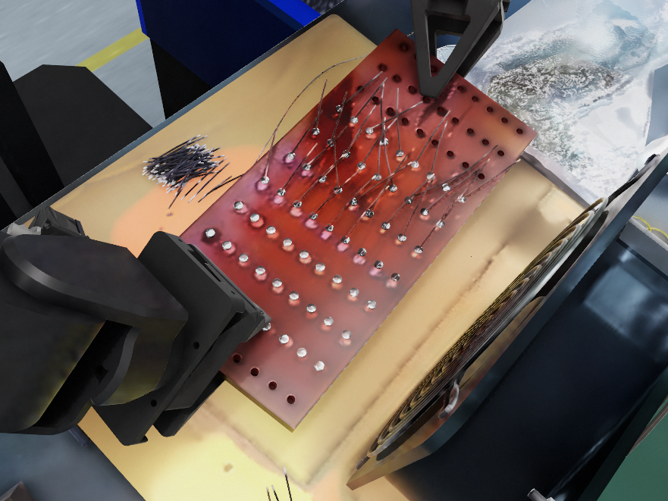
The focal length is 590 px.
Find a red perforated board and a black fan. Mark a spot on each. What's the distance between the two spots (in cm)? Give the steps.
Red perforated board: at (417, 168), depth ≈ 45.8 cm
Black fan: at (584, 374), depth ≈ 25.1 cm
Offset in the image plane ≈ 14.5 cm
Depth offset = 45.8 - 25.1 = 20.7 cm
Straight-line distance = √(offset in the image plane² + depth offset²) = √(14.5² + 20.7²) = 25.3 cm
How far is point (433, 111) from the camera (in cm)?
47.8
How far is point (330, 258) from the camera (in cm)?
42.3
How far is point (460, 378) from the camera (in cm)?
26.8
